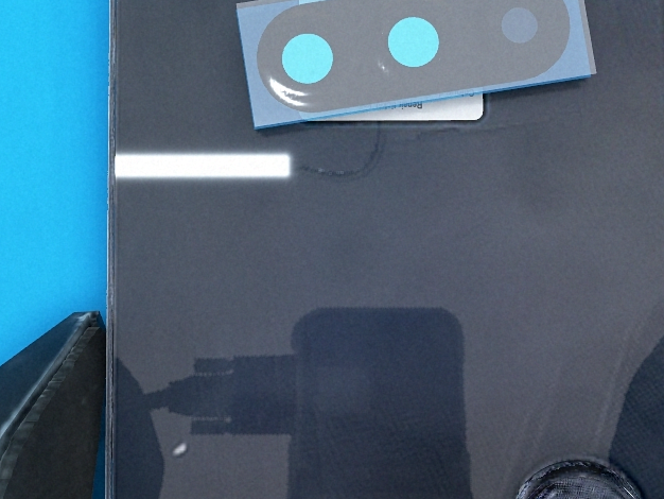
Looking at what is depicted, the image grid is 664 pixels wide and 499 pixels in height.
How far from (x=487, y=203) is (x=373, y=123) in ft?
0.06

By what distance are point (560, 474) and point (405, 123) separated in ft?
0.16

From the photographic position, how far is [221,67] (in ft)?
0.36

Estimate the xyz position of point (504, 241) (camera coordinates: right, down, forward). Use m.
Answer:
(0.023, -0.001, 0.107)

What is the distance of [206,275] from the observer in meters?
0.11

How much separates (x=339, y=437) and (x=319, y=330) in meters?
0.01

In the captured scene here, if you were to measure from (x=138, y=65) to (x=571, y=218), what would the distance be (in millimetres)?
61

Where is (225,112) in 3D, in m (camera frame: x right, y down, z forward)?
(-0.014, -0.018, 0.108)

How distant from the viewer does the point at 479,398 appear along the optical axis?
10.6cm

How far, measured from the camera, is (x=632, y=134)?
4.20 inches

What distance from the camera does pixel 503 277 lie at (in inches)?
4.19

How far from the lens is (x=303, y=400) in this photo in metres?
0.11

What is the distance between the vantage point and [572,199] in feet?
0.35

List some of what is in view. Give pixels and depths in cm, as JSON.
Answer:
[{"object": "rectangular film", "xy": [442, 37], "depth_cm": 10.4}]

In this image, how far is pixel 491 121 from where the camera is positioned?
0.11 meters
